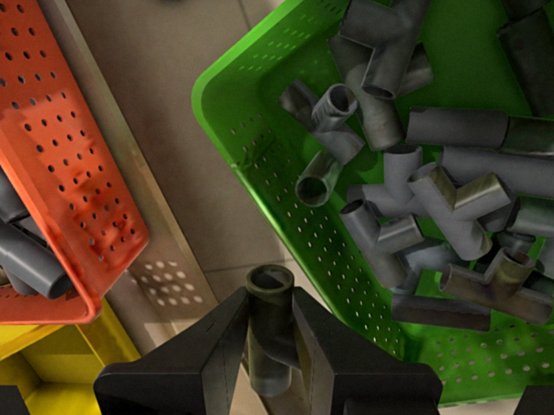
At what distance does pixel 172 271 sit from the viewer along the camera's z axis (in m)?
0.30

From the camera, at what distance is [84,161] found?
0.24 m

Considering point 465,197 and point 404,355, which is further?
point 404,355

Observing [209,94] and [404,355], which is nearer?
[209,94]

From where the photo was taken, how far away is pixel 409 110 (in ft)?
0.82

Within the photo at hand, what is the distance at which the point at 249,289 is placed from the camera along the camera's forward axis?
0.517ft

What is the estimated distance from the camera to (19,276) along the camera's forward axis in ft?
0.80

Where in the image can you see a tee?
[494,296]

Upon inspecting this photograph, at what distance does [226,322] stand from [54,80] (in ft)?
0.65

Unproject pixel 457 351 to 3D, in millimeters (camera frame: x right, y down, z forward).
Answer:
(140, 112, 285)

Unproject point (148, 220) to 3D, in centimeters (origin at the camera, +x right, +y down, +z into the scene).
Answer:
(-9.8, 1.0, 28.3)

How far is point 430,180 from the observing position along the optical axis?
22.4cm

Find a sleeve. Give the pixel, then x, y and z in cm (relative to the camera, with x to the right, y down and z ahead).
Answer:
(488, 132), at (12.4, -4.4, 22.2)

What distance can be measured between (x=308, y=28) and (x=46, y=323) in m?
0.25

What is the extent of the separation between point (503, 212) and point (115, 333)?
331 mm

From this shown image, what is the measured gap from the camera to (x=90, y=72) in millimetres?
242

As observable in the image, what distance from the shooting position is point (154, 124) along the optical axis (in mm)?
320

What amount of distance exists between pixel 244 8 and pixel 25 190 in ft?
0.59

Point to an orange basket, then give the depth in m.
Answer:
(50,209), 0.208 m

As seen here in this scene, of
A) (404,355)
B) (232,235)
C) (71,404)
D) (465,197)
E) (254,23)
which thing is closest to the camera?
(465,197)
